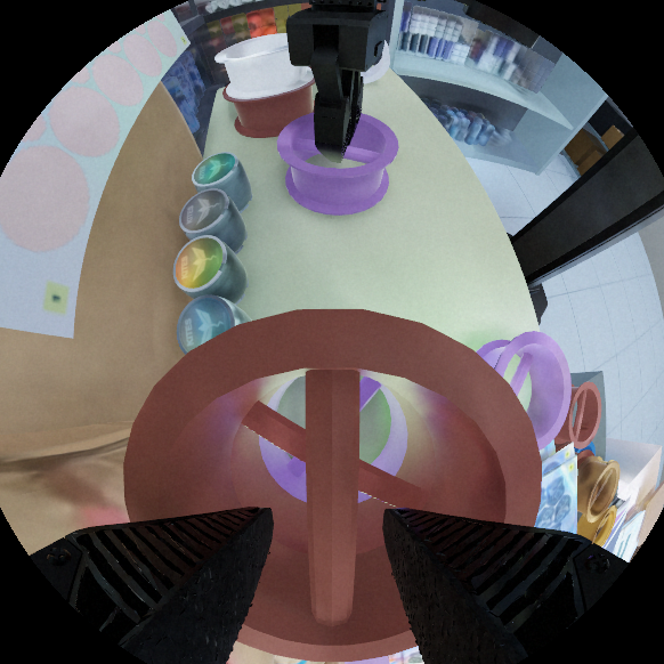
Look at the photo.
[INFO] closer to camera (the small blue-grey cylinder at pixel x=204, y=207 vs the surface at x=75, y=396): surface at x=75, y=396
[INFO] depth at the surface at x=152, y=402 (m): 0.05
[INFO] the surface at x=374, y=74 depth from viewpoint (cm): 31
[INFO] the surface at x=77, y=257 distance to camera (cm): 6
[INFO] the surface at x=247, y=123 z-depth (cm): 29
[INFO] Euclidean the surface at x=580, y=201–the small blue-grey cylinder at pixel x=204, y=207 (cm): 68
